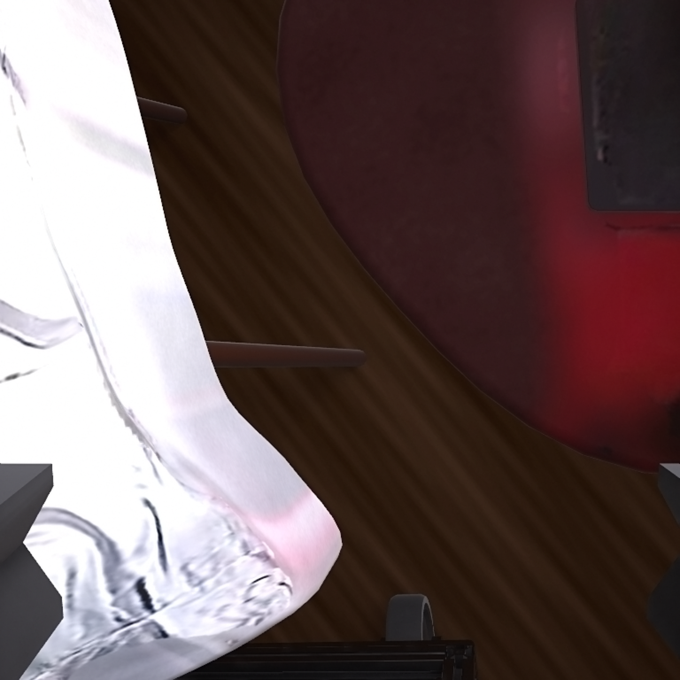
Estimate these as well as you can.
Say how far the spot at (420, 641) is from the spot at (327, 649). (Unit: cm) 10.0
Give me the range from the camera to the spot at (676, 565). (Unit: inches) 3.3
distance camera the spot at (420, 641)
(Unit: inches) 27.3
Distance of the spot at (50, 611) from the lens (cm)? 8.2
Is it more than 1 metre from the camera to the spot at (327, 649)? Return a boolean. False
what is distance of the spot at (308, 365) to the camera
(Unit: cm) 76.3
